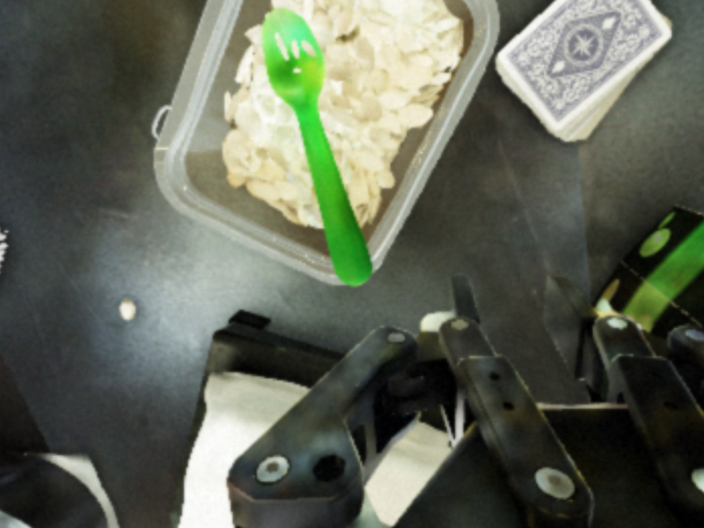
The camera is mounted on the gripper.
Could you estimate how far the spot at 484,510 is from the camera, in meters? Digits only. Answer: 0.071
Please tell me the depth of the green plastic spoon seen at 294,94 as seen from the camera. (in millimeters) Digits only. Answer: 242
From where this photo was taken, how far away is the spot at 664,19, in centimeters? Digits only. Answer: 22.9
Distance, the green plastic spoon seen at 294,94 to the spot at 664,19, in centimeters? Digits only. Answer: 23.5
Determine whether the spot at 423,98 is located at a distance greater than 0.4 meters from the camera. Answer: Nope.
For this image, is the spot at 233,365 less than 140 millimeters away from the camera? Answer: Nope.
